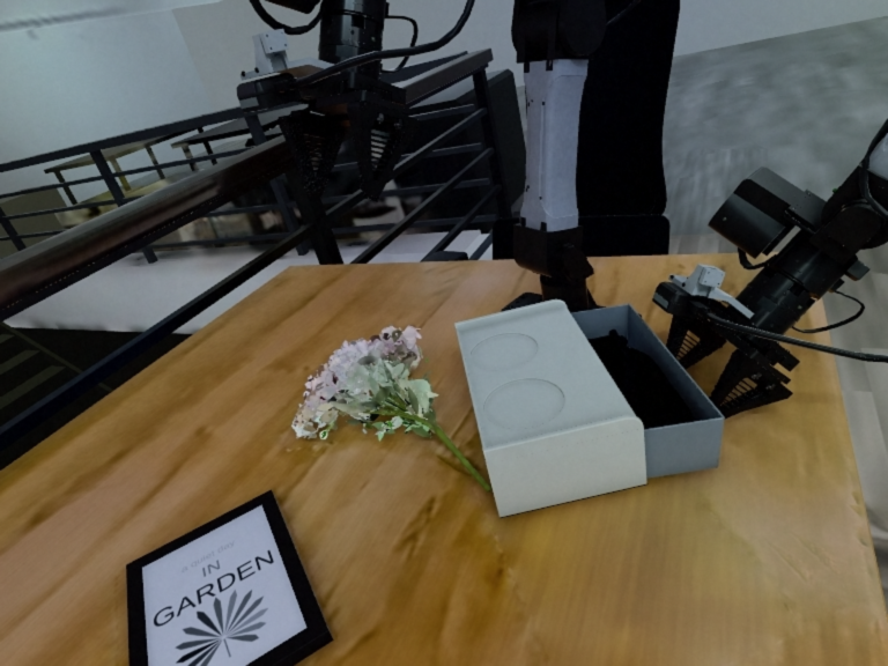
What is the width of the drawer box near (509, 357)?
The real-world width of the drawer box near (509, 357) is close to 8.7 in.

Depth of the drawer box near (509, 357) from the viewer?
The drawer box near (509, 357) appears at a camera distance of 24.8 in.

